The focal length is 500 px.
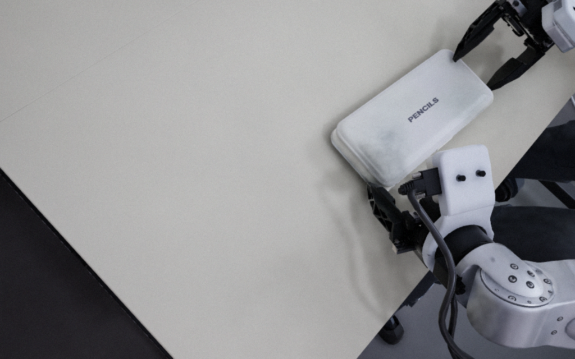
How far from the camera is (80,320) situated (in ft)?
3.618

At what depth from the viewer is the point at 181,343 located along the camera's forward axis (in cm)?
43.9

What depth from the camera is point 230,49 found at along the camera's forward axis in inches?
22.30

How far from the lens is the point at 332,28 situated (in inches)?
24.01

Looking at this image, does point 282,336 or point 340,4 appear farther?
point 340,4

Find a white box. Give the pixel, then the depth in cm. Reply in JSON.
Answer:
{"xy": [384, 123], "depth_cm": 53.5}

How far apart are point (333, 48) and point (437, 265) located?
0.991 ft

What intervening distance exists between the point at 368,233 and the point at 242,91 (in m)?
0.205

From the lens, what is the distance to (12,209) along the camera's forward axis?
1.159 meters

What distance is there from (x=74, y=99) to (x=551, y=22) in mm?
482

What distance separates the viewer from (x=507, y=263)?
0.380 metres

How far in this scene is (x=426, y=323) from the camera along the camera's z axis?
1.273 metres

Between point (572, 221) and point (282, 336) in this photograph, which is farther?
point (572, 221)

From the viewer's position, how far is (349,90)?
58.1cm

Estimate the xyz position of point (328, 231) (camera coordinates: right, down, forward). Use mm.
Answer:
(42, 53, 509)

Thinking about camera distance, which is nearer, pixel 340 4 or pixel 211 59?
pixel 211 59

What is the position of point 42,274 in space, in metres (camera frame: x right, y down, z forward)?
(-0.550, 0.212, 1.122)

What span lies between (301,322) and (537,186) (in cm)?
128.6
